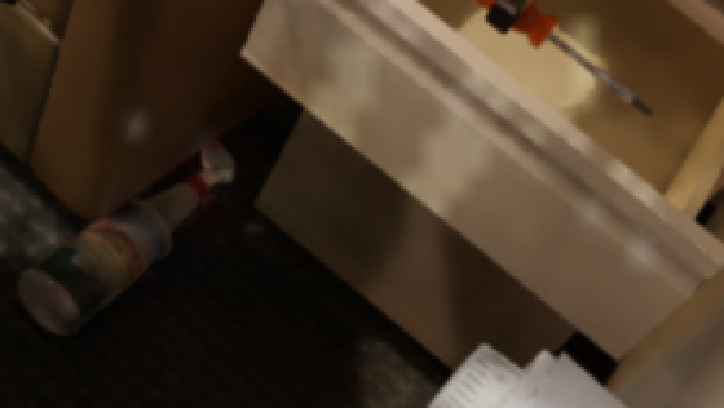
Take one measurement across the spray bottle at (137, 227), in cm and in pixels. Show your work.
Actual size ≈ 30.7 cm
Endpoints: (31, 317), (227, 153)
Size in pixels = √((227 − 31)² + (317 − 153)²) = 256 px
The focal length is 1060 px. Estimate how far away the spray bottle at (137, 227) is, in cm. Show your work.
Distance from the camera = focal length × actual size ÷ size in pixels = 1060 × 30.7 ÷ 256 = 127.1 cm
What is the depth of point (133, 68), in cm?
102.9
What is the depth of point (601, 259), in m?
0.78
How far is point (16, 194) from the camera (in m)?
1.27
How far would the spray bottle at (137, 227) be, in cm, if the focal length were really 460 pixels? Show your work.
Distance from the camera = focal length × actual size ÷ size in pixels = 460 × 30.7 ÷ 256 = 55.2 cm
